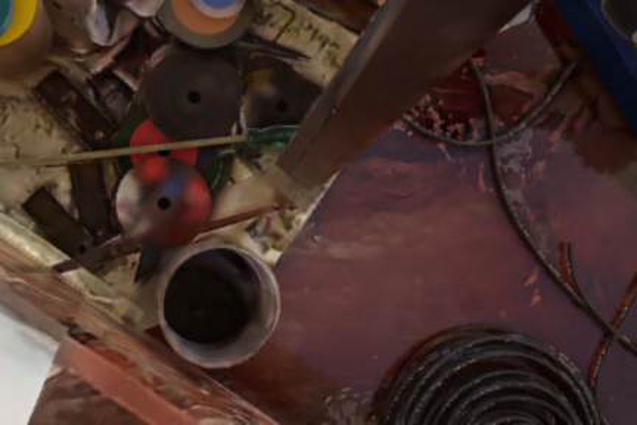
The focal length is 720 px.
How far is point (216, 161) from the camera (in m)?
0.785
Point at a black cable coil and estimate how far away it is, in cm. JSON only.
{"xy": [404, 410], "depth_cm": 79.9}
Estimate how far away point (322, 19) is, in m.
0.805
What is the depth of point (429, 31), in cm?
30.2
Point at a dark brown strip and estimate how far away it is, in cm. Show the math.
Pixel: (99, 130)
Edge pixels: (44, 78), (105, 143)
Apparent span = sqrt((105 - 44)^2 + (143 - 78)^2) = 89 px
Real span ≈ 9.0 cm
Depth = focal length * real span / apparent span = 720 * 9.0 / 89 = 72.8 cm
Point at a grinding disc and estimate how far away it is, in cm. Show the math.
Pixel: (188, 83)
Edge pixels: (144, 99), (240, 89)
Apparent span = sqrt((240 - 144)^2 + (99 - 89)^2) = 97 px
Real span ≈ 10.3 cm
Depth = focal length * real span / apparent span = 720 * 10.3 / 97 = 76.5 cm
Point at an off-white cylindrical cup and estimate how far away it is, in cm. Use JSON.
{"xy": [232, 288], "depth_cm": 78.7}
